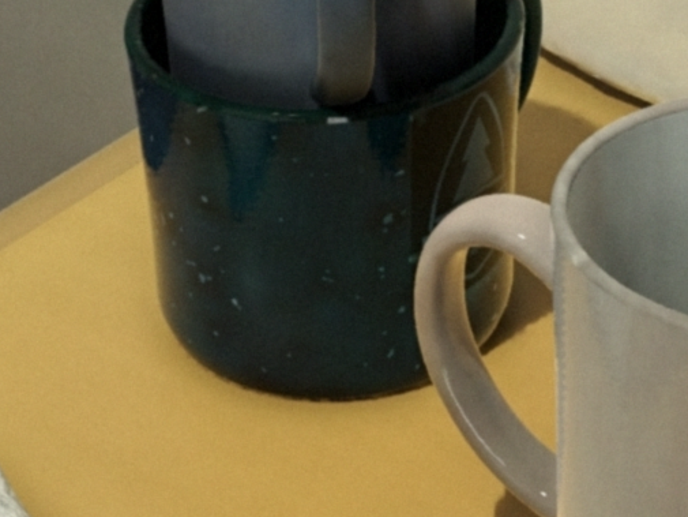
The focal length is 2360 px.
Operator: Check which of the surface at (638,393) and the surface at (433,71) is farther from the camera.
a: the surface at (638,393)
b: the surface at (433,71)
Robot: b: the surface at (433,71)
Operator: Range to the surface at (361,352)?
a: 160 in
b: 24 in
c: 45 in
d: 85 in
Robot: b: 24 in
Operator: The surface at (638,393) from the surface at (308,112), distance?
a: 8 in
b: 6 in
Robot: b: 6 in
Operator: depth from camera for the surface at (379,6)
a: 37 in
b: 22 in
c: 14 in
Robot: b: 22 in
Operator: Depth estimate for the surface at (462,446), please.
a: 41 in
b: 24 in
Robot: b: 24 in
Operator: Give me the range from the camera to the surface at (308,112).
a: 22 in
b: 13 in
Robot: a: 22 in
